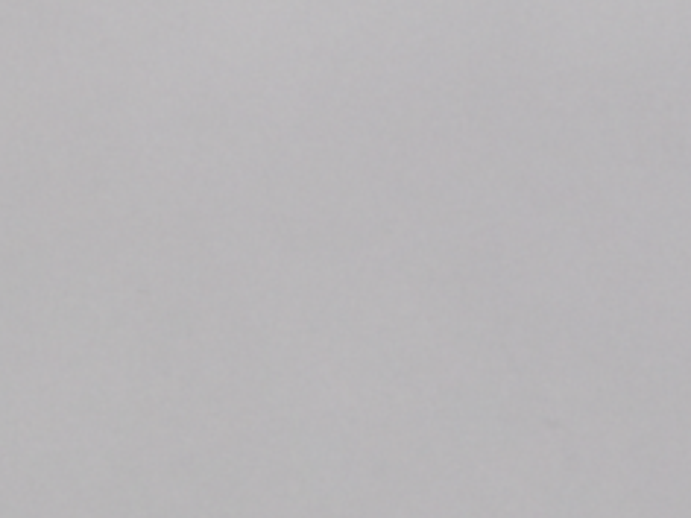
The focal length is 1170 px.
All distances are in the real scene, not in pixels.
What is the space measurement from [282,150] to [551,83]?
0.277 feet

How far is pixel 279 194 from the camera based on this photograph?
0.276 meters

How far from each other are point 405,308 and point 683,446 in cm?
6.2

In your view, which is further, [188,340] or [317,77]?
[317,77]

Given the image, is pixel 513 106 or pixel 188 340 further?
pixel 513 106

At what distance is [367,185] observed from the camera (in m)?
0.282

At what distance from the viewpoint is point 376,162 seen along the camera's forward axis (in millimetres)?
290

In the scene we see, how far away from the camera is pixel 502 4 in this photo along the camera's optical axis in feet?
1.176

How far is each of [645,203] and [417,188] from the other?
0.184 feet

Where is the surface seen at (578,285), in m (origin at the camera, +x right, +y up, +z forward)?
(0.051, -0.006, 0.261)

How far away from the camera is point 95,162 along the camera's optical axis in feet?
0.917

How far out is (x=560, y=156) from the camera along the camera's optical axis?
0.298 meters

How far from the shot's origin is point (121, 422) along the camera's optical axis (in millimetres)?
220

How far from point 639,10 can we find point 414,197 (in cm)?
12.9

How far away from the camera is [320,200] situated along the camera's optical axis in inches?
10.87

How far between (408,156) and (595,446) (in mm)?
96

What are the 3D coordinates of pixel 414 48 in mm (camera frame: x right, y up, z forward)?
(20, 61, 334)

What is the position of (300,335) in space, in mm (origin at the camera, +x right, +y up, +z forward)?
(-9, -15, 242)

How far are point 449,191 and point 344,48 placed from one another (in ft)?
0.227

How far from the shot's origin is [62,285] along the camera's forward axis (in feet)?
0.808
